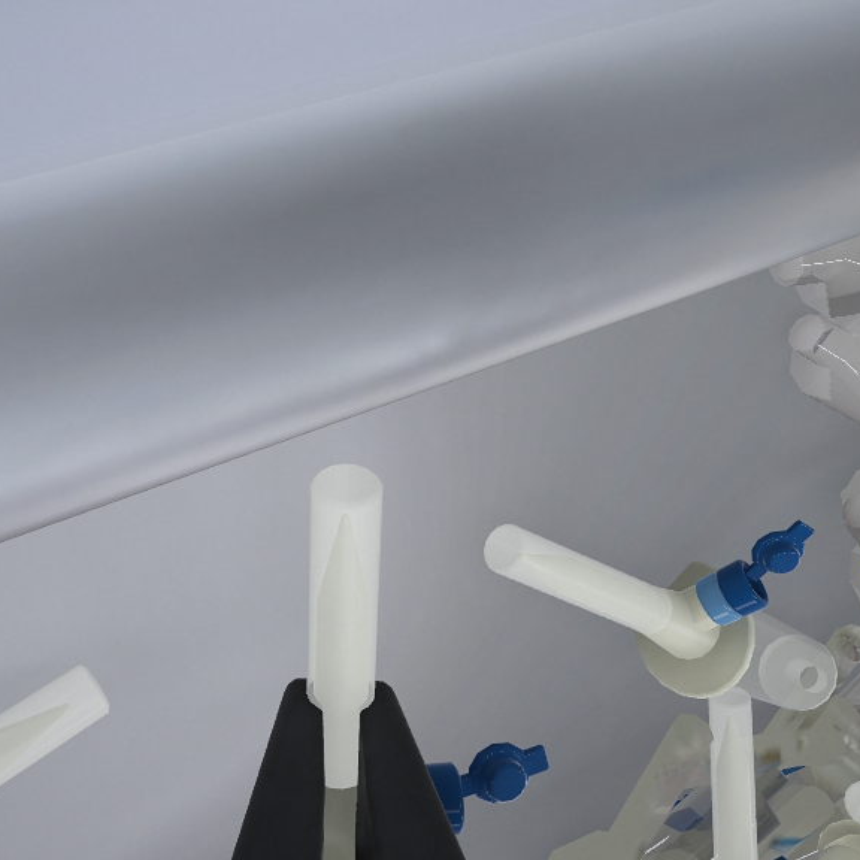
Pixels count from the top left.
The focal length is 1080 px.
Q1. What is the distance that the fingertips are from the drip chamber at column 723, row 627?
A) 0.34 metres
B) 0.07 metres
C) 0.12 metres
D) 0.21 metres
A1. B

